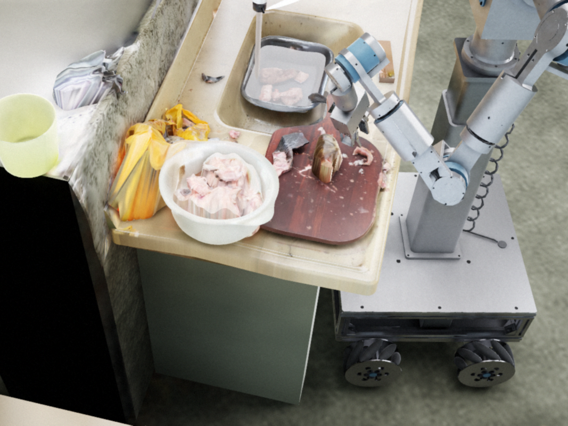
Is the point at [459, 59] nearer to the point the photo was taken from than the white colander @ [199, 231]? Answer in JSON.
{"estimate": false}
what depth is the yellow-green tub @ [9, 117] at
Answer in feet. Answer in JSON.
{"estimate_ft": 4.9}
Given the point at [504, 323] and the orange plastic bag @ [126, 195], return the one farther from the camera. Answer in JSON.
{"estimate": "point at [504, 323]"}
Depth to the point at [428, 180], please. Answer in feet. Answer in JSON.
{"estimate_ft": 4.9}
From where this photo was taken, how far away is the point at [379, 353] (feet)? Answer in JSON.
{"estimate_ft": 7.9}
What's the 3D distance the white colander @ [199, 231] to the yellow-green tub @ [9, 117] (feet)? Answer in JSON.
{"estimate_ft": 1.5}
